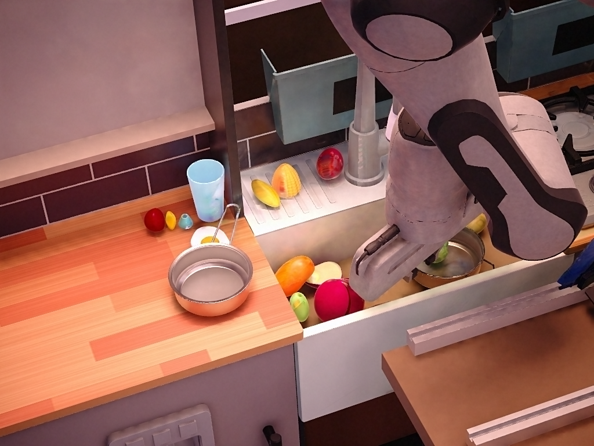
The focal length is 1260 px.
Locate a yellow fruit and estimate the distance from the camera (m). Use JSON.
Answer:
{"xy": [268, 195], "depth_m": 1.507}

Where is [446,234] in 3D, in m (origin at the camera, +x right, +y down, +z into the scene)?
(0.163, 0.012, 1.373)

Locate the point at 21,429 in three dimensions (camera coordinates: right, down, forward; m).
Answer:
(-0.286, 0.214, 1.305)

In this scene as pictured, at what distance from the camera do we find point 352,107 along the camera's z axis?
151.9cm

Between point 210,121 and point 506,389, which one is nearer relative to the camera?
point 506,389

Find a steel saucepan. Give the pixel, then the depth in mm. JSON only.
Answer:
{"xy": [196, 269], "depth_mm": 1444}

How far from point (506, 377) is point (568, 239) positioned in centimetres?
16.2

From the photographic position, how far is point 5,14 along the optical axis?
4.285ft

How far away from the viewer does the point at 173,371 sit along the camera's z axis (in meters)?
1.337

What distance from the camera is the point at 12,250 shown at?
4.864ft

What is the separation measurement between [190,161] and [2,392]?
371 millimetres

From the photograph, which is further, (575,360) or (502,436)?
(575,360)

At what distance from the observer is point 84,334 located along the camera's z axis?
1.381 meters

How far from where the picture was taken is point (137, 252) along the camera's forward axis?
4.823ft

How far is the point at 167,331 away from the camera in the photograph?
1.380 metres

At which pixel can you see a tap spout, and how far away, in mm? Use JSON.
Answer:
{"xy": [362, 97], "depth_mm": 1460}

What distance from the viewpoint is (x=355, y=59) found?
4.783 feet

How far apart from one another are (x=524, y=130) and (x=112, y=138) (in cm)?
47.2

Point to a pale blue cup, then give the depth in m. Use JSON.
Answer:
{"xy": [200, 174], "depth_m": 1.493}

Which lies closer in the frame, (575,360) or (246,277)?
(575,360)

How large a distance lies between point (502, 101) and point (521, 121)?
0.096 ft
